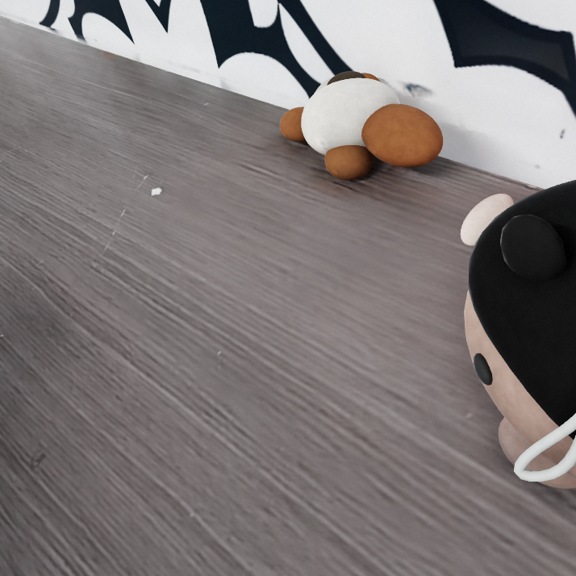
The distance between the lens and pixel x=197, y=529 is 19.4cm.
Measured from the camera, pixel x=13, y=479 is 22.4cm away.
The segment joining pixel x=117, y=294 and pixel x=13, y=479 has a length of 10.4cm.
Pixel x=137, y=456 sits 21.9cm from the camera.
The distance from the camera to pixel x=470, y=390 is 20.8cm.
